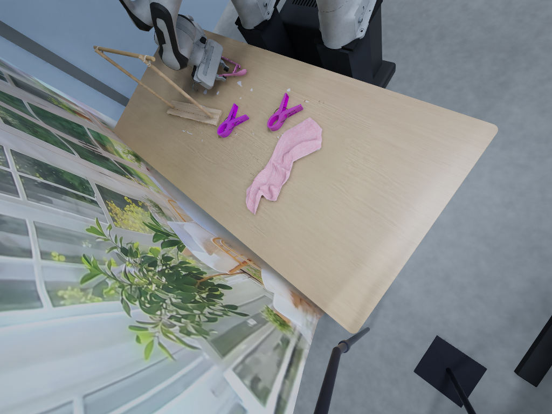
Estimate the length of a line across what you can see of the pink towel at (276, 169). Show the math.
True span ~ 40.0 cm
Edges: (246, 205), (316, 123)
Span in pixels = sqrt((316 - 246)**2 + (205 - 123)**2) = 108 px
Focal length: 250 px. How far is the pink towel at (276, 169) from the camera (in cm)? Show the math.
Distance from the camera = focal length * true span / span in pixels = 250 * 40.0 / 108 = 92.6 cm
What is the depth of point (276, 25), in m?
1.152
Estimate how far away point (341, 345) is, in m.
0.637
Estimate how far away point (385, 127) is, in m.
0.801
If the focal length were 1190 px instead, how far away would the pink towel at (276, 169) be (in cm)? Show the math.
Distance from the camera = focal length * true span / span in pixels = 1190 * 40.0 / 108 = 440.7 cm
